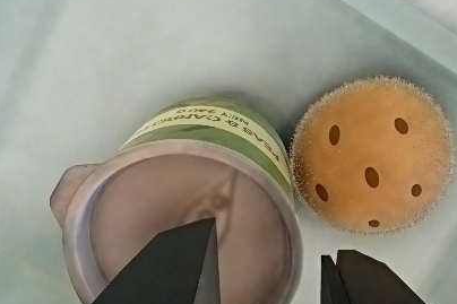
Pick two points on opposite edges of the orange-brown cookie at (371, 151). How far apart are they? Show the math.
Actual span ~ 5.6 cm
Endpoints: (358, 80), (387, 235)
Span in pixels = sqrt((387 - 358)**2 + (235 - 80)**2) = 158 px
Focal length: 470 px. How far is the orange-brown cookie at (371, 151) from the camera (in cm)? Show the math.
Depth = focal length * actual span / span in pixels = 470 * 5.6 / 158 = 16.7 cm
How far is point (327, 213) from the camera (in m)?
0.16
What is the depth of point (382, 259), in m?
0.20
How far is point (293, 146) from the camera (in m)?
0.17
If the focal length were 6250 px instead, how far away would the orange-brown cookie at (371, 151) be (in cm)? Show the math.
Depth = focal length * actual span / span in pixels = 6250 * 5.6 / 158 = 221.5 cm
